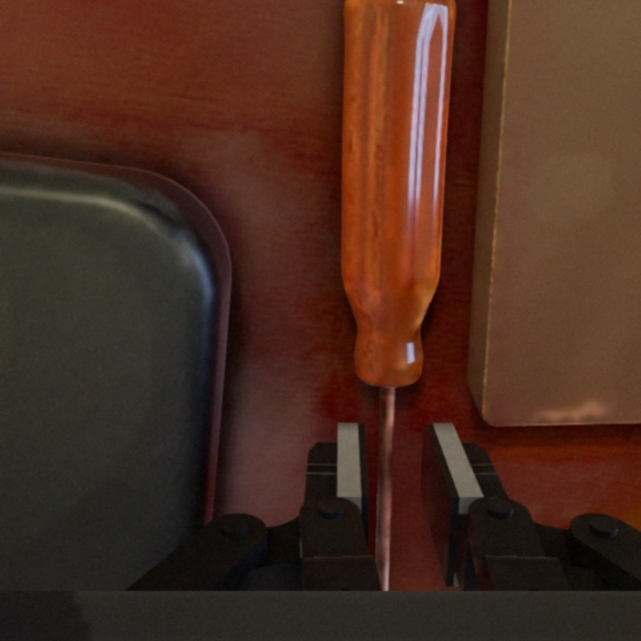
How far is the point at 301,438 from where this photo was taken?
0.683 feet

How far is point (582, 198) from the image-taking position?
0.166 metres

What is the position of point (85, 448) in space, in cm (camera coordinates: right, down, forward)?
(-5.3, 2.9, 17.1)

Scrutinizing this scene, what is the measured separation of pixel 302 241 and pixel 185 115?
41 mm

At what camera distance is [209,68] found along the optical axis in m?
0.177

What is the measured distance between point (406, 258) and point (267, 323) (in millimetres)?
46

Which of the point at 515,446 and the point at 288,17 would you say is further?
the point at 515,446

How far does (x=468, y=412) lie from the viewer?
20.6cm

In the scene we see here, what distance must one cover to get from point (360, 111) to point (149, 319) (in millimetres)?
63

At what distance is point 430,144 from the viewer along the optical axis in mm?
163

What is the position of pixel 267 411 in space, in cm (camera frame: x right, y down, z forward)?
(-1.4, 2.5, 20.6)

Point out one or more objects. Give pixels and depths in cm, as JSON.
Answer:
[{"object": "orange handled screwdriver", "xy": [378, 218], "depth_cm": 16.6}]

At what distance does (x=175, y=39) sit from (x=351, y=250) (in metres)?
0.064

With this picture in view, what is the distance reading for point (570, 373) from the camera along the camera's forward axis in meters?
0.180

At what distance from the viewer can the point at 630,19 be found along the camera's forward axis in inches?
6.08

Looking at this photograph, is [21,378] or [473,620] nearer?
[473,620]

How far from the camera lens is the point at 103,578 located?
7.19 inches
